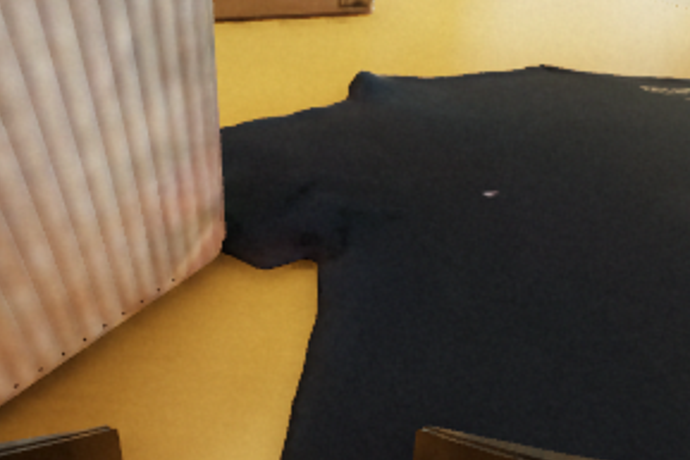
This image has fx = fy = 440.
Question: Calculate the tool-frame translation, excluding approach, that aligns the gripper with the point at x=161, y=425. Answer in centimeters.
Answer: left by 2.9 cm; down by 2.2 cm

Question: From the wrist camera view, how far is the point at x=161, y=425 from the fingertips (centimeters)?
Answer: 4.5 cm

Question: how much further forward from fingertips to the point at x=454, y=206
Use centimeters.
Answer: 11.6 cm

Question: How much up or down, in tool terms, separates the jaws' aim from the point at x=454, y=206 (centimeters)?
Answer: up by 0.6 cm

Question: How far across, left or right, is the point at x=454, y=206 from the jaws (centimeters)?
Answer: right by 7.5 cm

